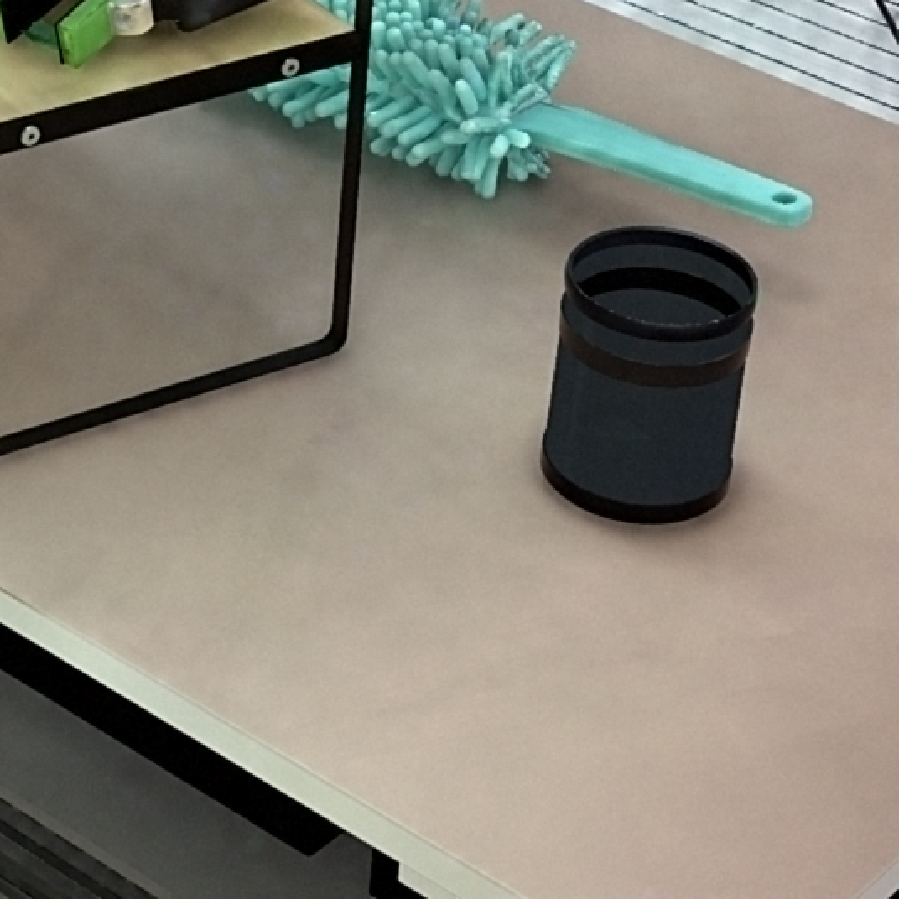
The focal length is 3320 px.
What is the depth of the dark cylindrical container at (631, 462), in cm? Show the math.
True span: about 12.5 cm
Edge pixels: (630, 522), (668, 228)
Span in pixels = sqrt((668 - 630)^2 + (522 - 228)^2) = 296 px
Depth = focal length * true span / span in pixels = 3320 * 12.5 / 296 = 140.2 cm
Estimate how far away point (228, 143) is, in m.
1.65
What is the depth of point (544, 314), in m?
1.52
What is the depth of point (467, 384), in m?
1.47
